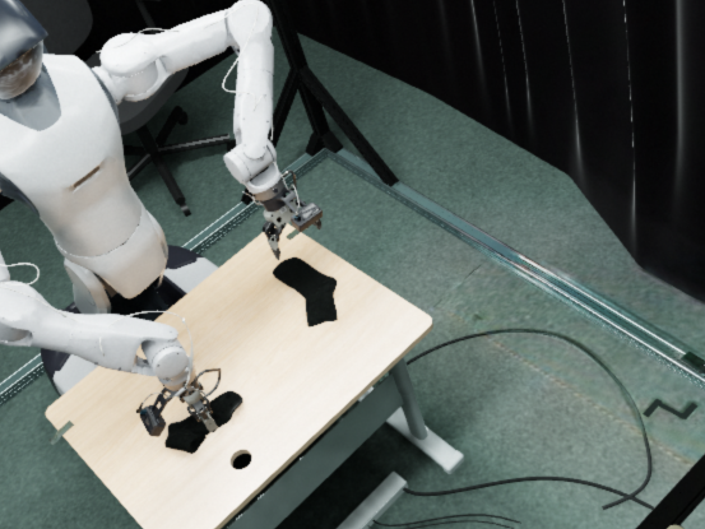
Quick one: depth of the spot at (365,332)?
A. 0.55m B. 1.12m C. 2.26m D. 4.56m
C
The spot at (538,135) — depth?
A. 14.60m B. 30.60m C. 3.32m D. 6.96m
C
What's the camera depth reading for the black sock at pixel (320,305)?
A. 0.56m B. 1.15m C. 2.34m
C
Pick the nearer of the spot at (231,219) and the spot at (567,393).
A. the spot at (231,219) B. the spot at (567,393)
B
